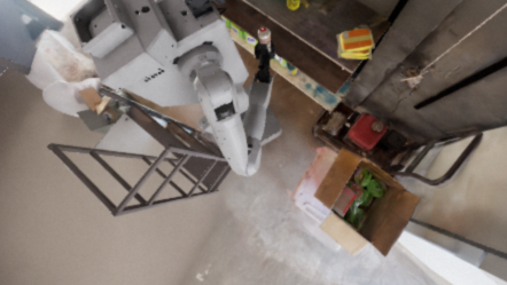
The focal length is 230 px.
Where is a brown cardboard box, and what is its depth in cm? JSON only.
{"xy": [379, 221], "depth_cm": 131.6}
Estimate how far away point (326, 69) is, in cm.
138.2
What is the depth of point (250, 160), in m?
1.00
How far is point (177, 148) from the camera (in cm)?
98.3
